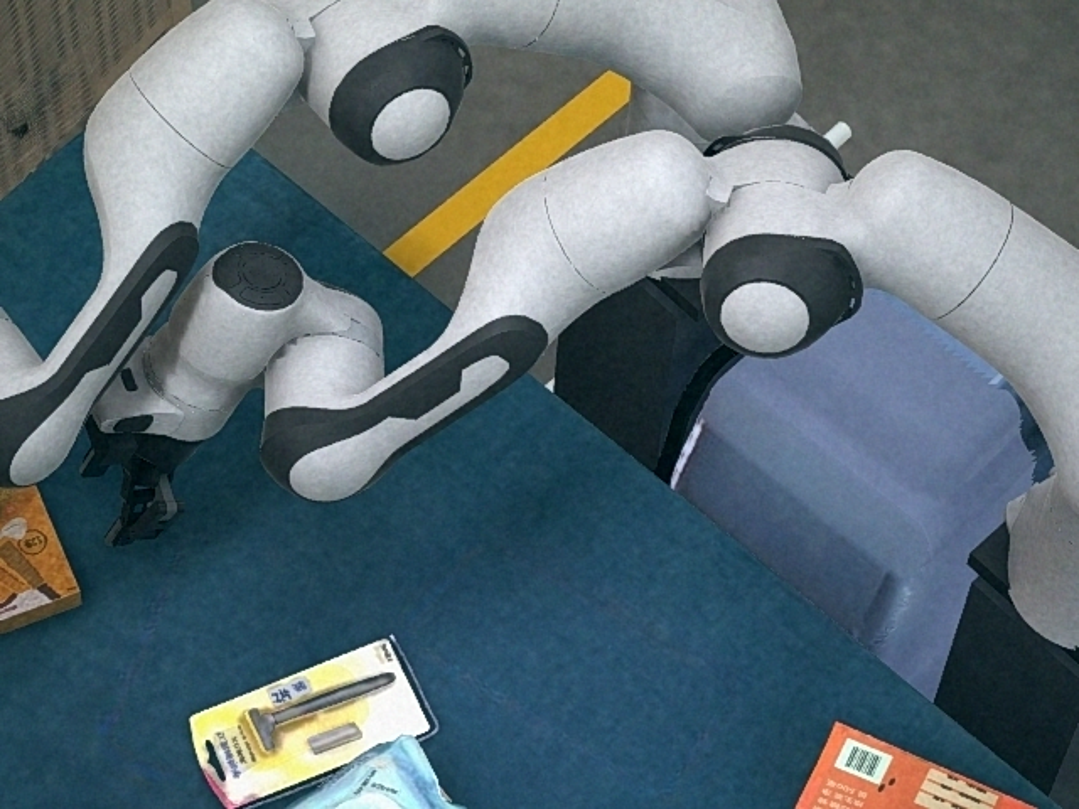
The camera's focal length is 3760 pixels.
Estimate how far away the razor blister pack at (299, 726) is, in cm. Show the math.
Actual size ≈ 18.8 cm
Edge pixels: (201, 766), (407, 684)
Size in pixels = √((407 − 201)² + (766 − 684)²) = 222 px
Distance = focal length × actual size / size in pixels = 3760 × 18.8 / 222 = 318.4 cm
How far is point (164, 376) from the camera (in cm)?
301.6
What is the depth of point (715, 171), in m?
2.899
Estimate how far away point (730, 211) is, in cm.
287.1
